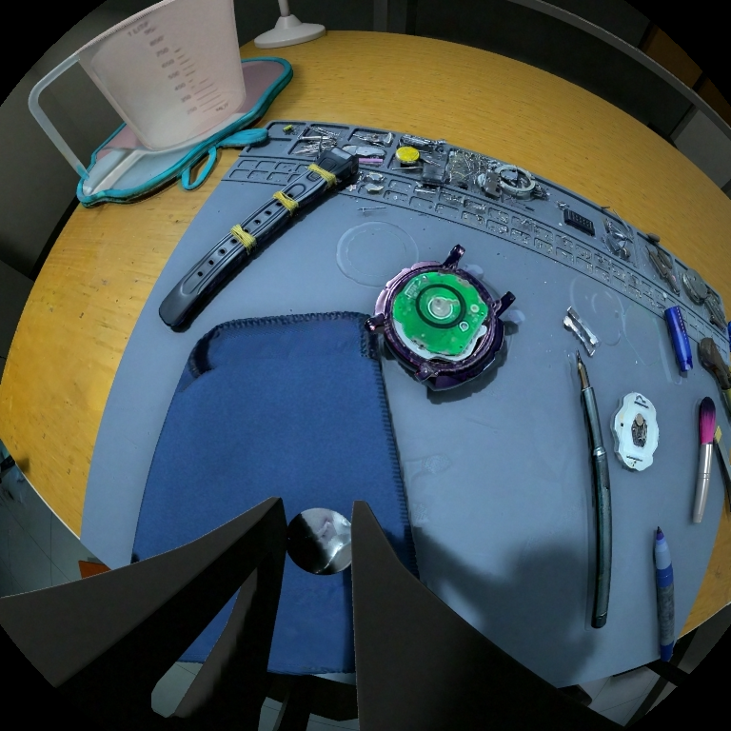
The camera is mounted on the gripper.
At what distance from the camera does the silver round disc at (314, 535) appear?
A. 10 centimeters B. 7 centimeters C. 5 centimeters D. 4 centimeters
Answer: B
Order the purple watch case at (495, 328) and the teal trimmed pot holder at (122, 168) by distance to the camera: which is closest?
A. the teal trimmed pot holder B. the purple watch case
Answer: B
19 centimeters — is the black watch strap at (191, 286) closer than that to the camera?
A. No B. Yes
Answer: B
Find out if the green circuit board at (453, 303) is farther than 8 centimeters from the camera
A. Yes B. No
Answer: A
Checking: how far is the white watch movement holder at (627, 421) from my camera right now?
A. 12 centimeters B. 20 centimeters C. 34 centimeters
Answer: A
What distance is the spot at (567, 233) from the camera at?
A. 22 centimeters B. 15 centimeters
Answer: B
